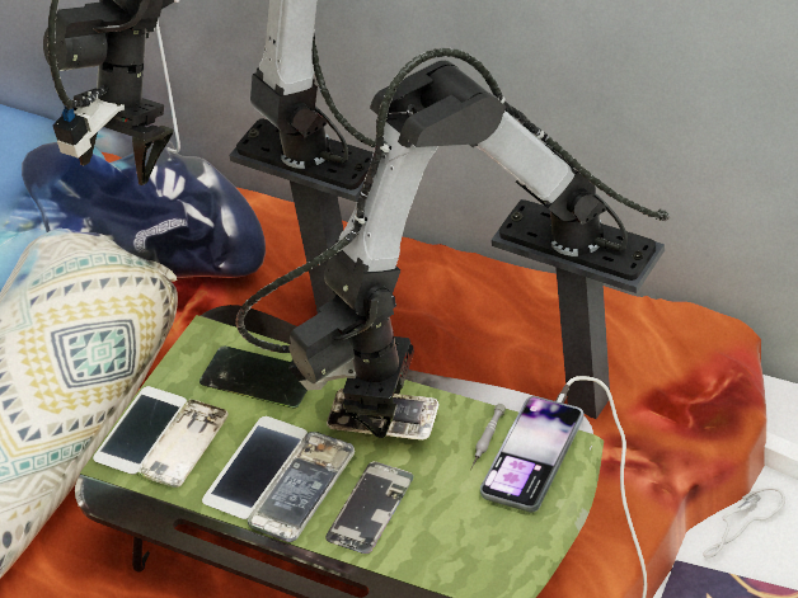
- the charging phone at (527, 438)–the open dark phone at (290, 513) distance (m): 0.3
